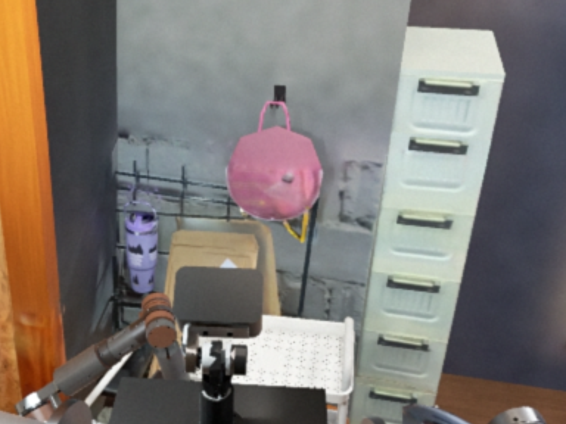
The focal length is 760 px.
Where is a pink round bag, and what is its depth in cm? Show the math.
Position in the image: (263, 168)
Edges: (238, 142), (319, 186)
Apparent size = sqrt((319 - 238)^2 + (186 - 142)^2) = 92 px
Actual size ≈ 22.7 cm
Distance = focal length * actual size / apparent size = 760 * 22.7 / 92 = 187.5 cm
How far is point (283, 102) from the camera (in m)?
1.800
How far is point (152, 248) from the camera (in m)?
2.073
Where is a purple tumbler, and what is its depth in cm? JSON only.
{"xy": [140, 276], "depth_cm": 210.2}
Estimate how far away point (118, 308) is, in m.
2.264
